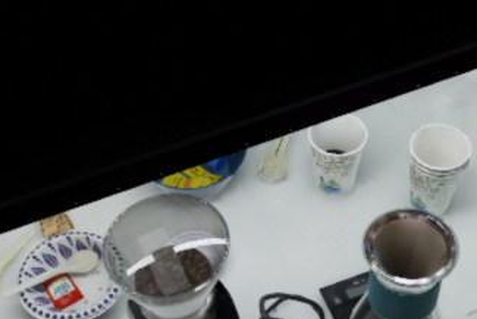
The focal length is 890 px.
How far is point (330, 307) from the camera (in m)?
1.272
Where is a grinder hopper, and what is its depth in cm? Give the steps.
Position in the image: (191, 238)
Endpoints: (110, 274), (224, 217)
Size in the image = sqrt((224 - 110)**2 + (274 - 217)**2) = 127 px
Real size ~ 13.6 cm
Distance = focal length * real size / size in the image = 890 * 13.6 / 127 = 95.3 cm
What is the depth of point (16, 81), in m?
0.525
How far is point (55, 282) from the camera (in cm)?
128.1
